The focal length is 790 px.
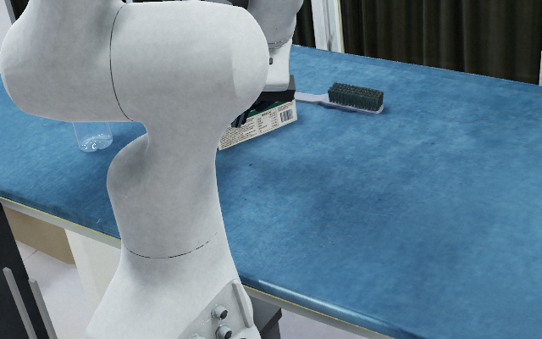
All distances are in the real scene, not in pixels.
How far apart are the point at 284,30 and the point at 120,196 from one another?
1.101 ft

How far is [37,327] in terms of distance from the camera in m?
1.32

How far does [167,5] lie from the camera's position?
0.71 m

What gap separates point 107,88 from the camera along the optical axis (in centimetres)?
70.4

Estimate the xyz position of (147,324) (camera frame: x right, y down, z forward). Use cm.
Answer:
(-12.6, 15.8, 81.0)

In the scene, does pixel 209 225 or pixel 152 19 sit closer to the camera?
pixel 152 19

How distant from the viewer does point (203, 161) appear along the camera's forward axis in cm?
76.5

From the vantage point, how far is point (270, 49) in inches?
39.49

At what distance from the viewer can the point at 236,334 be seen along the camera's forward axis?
885mm

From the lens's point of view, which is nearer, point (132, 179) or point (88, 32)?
point (88, 32)

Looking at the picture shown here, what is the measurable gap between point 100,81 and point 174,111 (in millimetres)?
70

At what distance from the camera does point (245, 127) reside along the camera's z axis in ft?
4.14

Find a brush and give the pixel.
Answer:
(337, 97)

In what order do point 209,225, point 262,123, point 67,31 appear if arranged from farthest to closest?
point 262,123 > point 209,225 > point 67,31

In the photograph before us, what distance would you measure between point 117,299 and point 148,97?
0.24 m

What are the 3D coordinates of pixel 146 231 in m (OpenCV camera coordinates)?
(-0.124, 0.062, 0.791)

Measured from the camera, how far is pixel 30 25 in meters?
0.70

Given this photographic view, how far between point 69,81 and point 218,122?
0.452 feet
